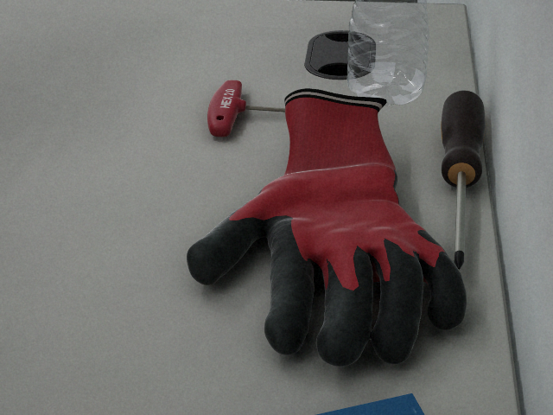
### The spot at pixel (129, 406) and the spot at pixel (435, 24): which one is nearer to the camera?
The spot at pixel (129, 406)

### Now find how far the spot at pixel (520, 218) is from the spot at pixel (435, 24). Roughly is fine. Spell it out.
Forty-one centimetres

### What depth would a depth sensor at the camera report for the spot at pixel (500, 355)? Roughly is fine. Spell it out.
Fifty-five centimetres

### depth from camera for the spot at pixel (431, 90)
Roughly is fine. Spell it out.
Eighty-two centimetres

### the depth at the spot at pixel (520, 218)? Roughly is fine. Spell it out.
Fifty-seven centimetres

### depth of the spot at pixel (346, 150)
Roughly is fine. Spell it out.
Sixty-nine centimetres

